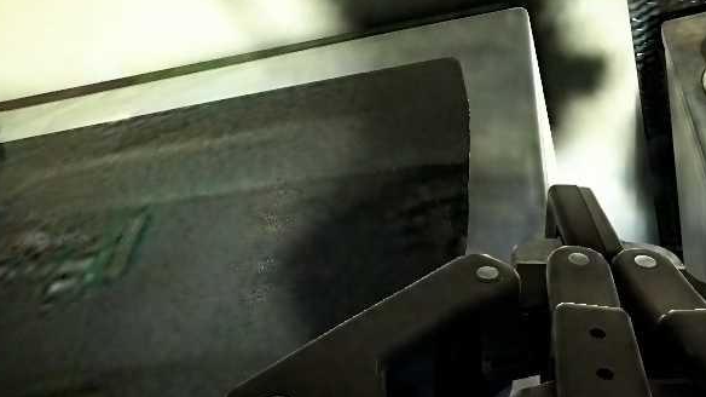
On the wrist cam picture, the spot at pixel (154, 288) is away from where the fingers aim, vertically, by 9.6cm down.
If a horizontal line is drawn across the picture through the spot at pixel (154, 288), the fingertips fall above it.
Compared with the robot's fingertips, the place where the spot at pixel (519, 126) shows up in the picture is higher.
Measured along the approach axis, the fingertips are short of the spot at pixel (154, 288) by 11.5cm.
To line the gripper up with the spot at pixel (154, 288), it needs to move 17.3cm to the left.
